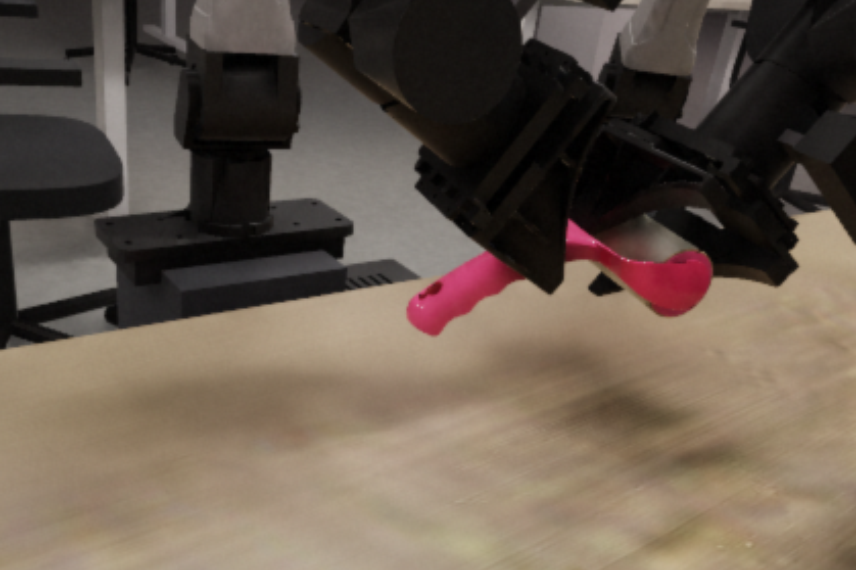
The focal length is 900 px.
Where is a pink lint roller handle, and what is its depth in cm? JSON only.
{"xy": [648, 278], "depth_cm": 49.8}
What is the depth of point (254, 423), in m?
0.506
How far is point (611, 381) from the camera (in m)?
0.603
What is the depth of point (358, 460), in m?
0.487
